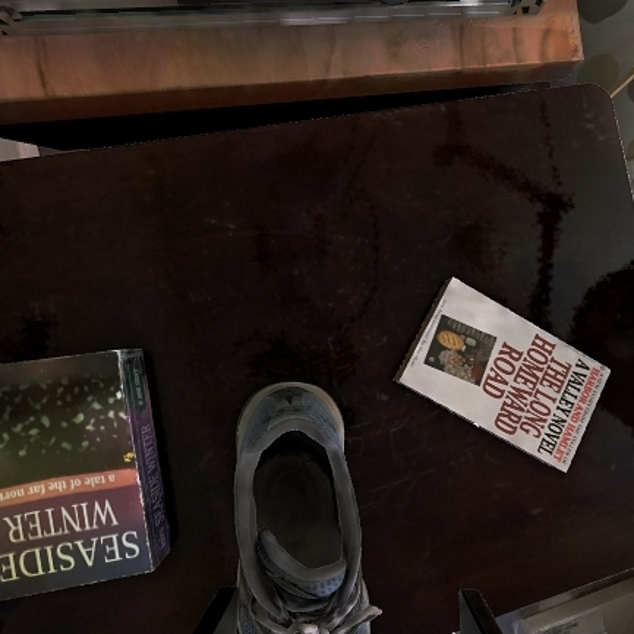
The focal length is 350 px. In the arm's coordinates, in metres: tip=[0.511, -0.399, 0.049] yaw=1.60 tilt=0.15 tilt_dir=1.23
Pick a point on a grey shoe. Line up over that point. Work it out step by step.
Grey shoe: pixel (293, 565)
Going straight down, the gripper lands at: (326, 487)
Offset right in the image ≈ -0.023 m
Offset up in the image ≈ -0.015 m
Image right, in the arm's axes = (cos(yaw), sin(yaw)) = (cos(1.60), sin(1.60)) = (-0.029, 1.000)
Image up, in the arm's axes = (-sin(yaw), cos(yaw)) = (-1.000, -0.029)
Move = offset right · image right + offset up · image up = -0.023 · (-0.029, 1.000) + (-0.015) · (-1.000, -0.029) = (0.016, -0.023) m
Target = tip + move = (0.511, -0.399) + (0.016, -0.023) = (0.527, -0.422) m
Distance to move = √(0.016² + (-0.023)²) = 0.028 m
Lined up to begin with (within 0.02 m)? 0.028 ≥ 0.02, so no
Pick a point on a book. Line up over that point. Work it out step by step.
Book: pixel (91, 485)
Going straight down, the gripper lands at: (326, 487)
Offset right in the image ≈ -0.171 m
Offset up in the image ≈ 0.009 m
Image right, in the arm's axes = (cos(yaw), sin(yaw)) = (cos(1.60), sin(1.60)) = (-0.029, 1.000)
Image up, in the arm's axes = (-sin(yaw), cos(yaw)) = (-1.000, -0.029)
Move = offset right · image right + offset up · image up = -0.171 · (-0.029, 1.000) + 0.009 · (-1.000, -0.029) = (-0.004, -0.171) m
Target = tip + move = (0.511, -0.399) + (-0.004, -0.171) = (0.507, -0.570) m
Distance to move = √((-0.004)² + (-0.171)²) = 0.171 m
Lined up to begin with (within 0.02 m)? 0.171 ≥ 0.02, so no
